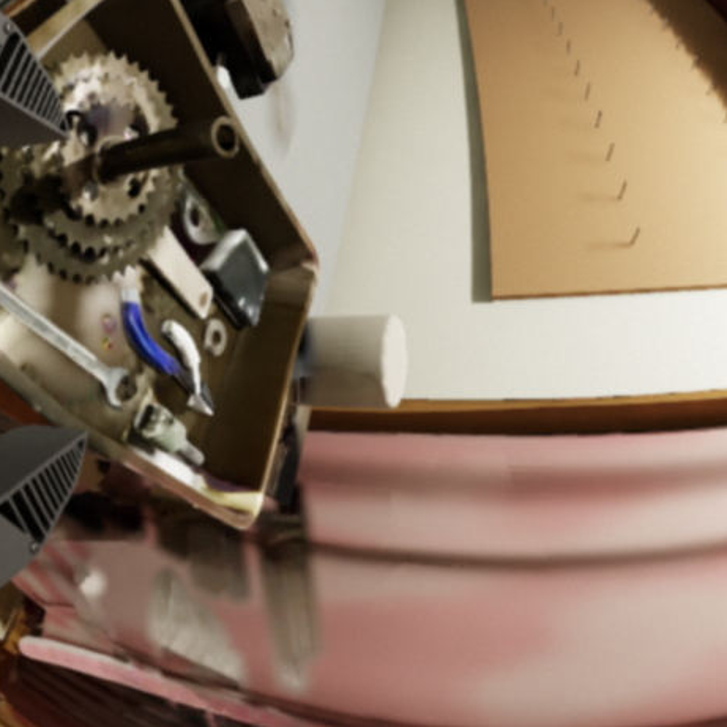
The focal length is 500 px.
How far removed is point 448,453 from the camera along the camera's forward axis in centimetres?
72.8

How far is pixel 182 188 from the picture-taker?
1.359 feet

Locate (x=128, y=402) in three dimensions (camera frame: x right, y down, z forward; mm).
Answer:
(-185, 36, 368)

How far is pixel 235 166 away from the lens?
1.378 ft

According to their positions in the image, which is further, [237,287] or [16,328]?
[237,287]

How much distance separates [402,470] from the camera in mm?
736

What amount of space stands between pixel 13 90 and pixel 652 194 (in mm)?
950

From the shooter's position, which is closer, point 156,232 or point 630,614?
point 156,232

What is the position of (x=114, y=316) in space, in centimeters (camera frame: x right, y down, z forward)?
(-19.0, -3.3, 34.9)

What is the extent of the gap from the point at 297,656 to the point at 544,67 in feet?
4.265

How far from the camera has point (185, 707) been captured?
588mm

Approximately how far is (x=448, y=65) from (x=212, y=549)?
124.7 centimetres

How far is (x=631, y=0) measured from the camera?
3.520 ft

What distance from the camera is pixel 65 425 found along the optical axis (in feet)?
0.760

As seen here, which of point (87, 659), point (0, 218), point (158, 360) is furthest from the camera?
point (87, 659)

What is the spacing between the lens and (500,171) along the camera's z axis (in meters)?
0.899

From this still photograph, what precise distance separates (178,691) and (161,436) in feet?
1.706
